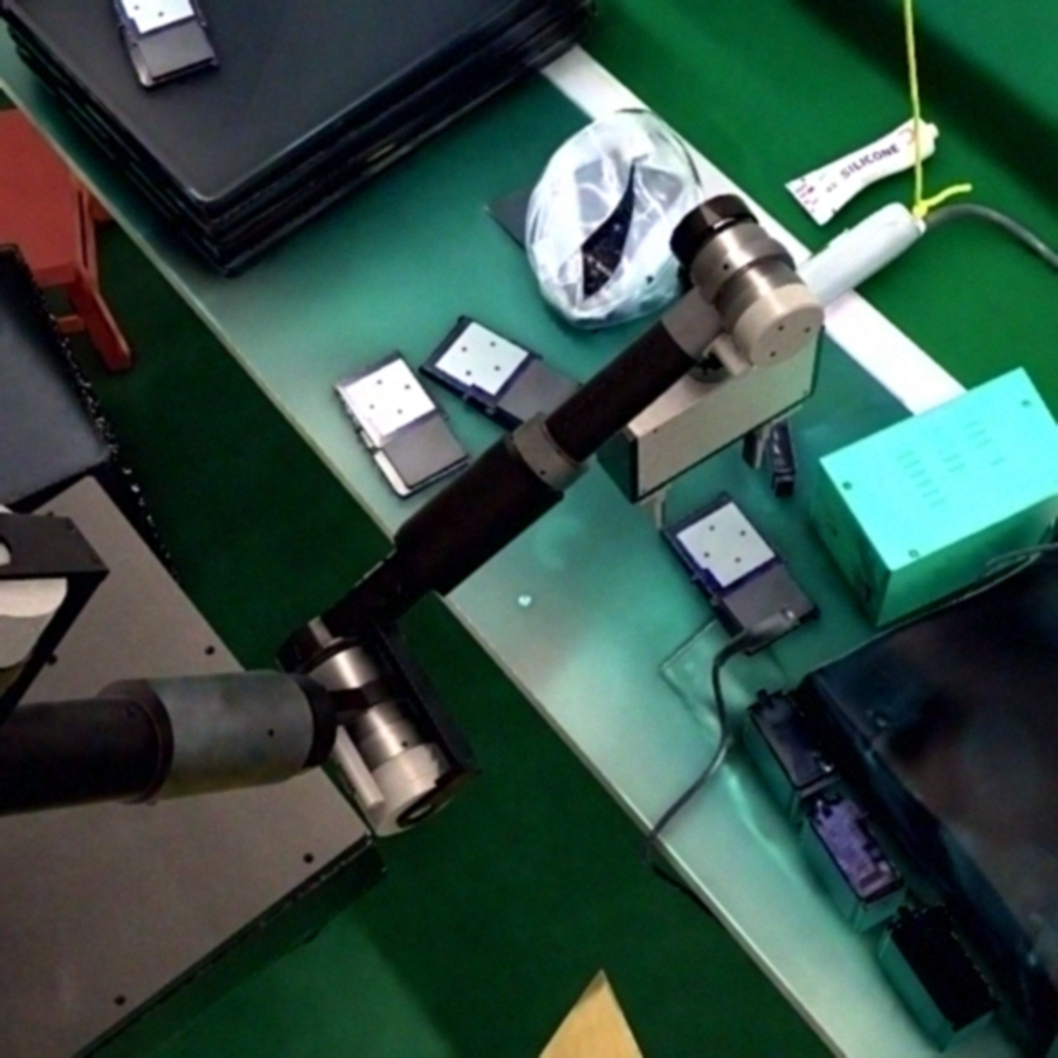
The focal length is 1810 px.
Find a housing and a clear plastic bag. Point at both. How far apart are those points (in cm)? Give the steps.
Housing: at (161, 27), depth ≈ 150.2 cm
Clear plastic bag: at (622, 174), depth ≈ 145.0 cm
Gap across the image ≈ 40.1 cm
Depth gap = 150.2 - 145.0 = 5.2 cm
Straight-line distance = √(gap across the image² + depth gap²) = √(40.1² + 5.2²) = 40.4 cm
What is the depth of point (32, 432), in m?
1.967
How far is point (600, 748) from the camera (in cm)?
129.2
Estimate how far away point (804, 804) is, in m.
1.220
